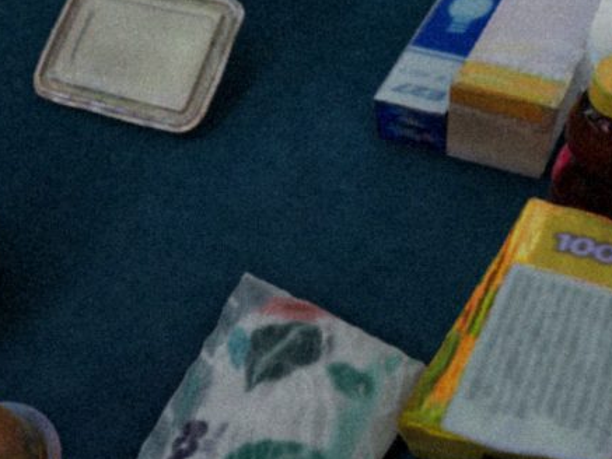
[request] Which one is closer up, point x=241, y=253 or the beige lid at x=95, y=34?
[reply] point x=241, y=253
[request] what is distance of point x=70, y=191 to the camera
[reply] about 22.0 in
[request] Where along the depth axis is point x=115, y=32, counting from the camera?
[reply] about 24.3 in
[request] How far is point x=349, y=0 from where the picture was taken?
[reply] about 26.4 in
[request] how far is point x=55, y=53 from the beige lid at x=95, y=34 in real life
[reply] about 1.7 in
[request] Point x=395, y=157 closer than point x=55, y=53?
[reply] yes
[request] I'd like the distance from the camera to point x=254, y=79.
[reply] about 24.3 in
